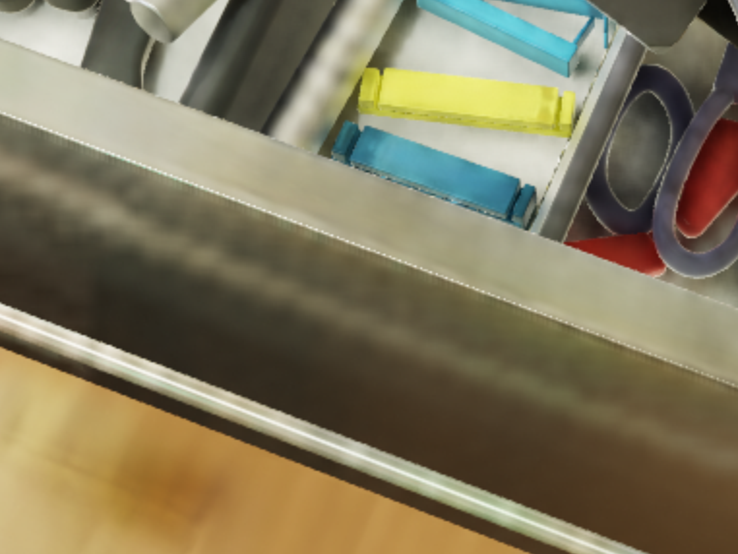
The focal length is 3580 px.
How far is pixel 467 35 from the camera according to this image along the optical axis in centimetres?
109.1

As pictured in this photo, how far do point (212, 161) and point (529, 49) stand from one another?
0.639ft

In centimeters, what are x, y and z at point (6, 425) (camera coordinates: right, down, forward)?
(-18.4, 7.5, 182.0)

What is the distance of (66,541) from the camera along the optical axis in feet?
5.879

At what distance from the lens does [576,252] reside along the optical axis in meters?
0.891

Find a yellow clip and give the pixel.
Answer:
[454, 97]

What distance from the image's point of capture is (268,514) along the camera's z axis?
5.877 feet

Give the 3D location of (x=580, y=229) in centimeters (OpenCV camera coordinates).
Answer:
(6.3, -1.4, 106.4)

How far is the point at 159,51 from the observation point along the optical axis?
43.14 inches

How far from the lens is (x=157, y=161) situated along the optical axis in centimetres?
90.9

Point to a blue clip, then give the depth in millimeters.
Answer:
(448, 2), 1083 millimeters

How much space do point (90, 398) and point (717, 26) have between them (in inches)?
38.83

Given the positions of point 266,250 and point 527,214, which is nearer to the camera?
point 266,250

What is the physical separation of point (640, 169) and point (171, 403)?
15.6 centimetres

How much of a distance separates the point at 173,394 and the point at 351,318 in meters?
0.058

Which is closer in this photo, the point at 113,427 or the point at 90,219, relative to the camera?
the point at 90,219

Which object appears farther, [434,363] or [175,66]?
[175,66]

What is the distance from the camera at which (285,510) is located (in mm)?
1792

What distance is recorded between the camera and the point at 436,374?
95.1 cm
